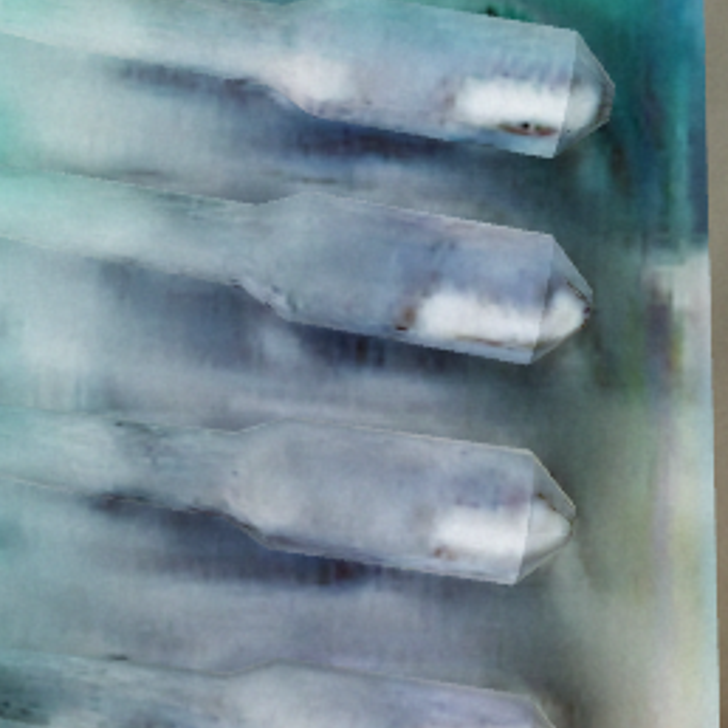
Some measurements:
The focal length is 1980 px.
The distance from the camera to point (57, 458) comes out to 0.199 m.
A straight line from point (421, 32) to the green blister card seen at (387, 433) would be 0.041 m long.
The depth at point (170, 678) is 0.199 m.
The distance between the lens and point (153, 258) is 0.203 m.
The depth at the green blister card seen at (387, 433) is 0.203 m.
The range from the camera to point (196, 153) is 0.208 m.
